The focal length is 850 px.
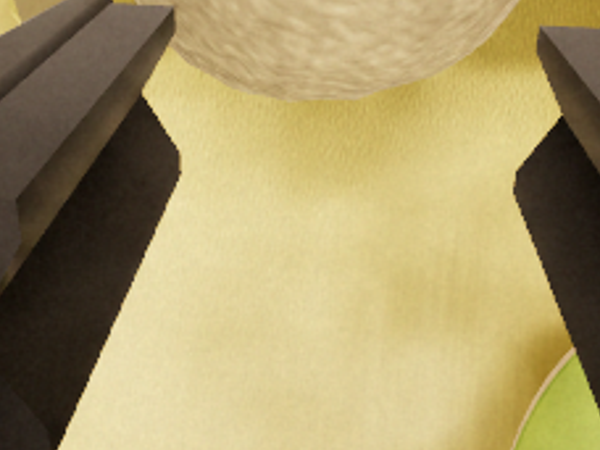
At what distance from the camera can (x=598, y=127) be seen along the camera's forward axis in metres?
0.075

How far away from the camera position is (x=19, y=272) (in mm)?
67

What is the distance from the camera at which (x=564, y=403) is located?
0.214 m

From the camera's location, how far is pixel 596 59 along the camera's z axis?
0.087m

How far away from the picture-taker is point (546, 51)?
0.096m

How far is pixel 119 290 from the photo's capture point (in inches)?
3.20

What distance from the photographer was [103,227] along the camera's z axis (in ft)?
0.271

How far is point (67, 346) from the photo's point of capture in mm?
69
